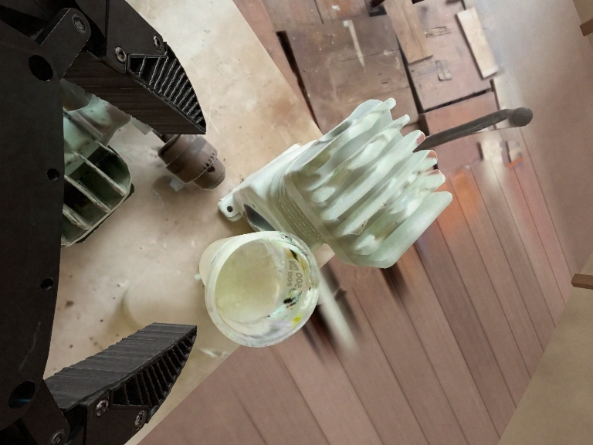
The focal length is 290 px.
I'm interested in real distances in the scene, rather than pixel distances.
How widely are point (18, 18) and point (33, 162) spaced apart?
0.05 metres

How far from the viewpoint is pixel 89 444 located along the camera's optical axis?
0.329 ft

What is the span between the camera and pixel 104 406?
105 mm

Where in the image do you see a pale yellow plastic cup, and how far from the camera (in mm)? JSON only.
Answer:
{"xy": [241, 287], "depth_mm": 282}

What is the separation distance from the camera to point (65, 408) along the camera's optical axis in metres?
0.10

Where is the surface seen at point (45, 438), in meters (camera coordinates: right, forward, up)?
(-0.067, 0.086, -0.059)

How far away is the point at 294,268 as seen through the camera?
0.984 ft

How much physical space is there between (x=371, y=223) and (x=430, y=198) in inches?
2.17

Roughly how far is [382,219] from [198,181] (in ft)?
0.78

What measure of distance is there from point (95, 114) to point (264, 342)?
0.22 metres

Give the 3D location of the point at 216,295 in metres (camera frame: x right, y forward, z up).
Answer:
(-0.070, 0.273, -0.066)

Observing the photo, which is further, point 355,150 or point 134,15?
point 355,150

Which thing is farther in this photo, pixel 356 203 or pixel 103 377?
pixel 356 203

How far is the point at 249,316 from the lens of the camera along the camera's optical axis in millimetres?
284

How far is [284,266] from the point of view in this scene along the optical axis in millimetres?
299

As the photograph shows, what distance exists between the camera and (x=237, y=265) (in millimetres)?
281

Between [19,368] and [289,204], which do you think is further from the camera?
[289,204]

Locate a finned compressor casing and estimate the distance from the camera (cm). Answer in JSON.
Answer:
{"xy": [322, 189], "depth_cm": 18.1}

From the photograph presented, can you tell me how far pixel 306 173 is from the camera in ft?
0.63
